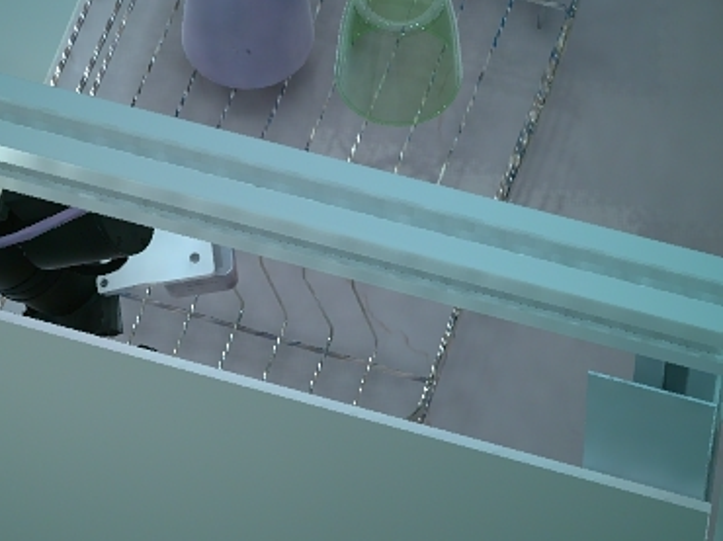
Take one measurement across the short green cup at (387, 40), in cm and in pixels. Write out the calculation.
Real span ~ 7.7 cm
Edges: (338, 40), (459, 40)
Span in pixels = 459 - 338 = 121 px
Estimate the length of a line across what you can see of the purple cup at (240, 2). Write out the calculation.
Real span ~ 7.9 cm
Edges: (186, 2), (308, 2)
Span in pixels = 308 - 186 = 122 px
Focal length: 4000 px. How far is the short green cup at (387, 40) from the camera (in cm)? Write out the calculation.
Distance from the camera = focal length * real span / span in pixels = 4000 * 7.7 / 121 = 254.5 cm
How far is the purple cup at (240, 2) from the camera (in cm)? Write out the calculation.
Distance from the camera = focal length * real span / span in pixels = 4000 * 7.9 / 122 = 259.0 cm
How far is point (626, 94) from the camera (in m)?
2.64
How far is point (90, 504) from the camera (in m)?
1.59
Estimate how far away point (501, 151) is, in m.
2.62
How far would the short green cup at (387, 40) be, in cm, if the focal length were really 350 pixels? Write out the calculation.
Distance from the camera = focal length * real span / span in pixels = 350 * 7.7 / 121 = 22.3 cm
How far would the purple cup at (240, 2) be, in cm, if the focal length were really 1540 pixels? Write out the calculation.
Distance from the camera = focal length * real span / span in pixels = 1540 * 7.9 / 122 = 99.7 cm
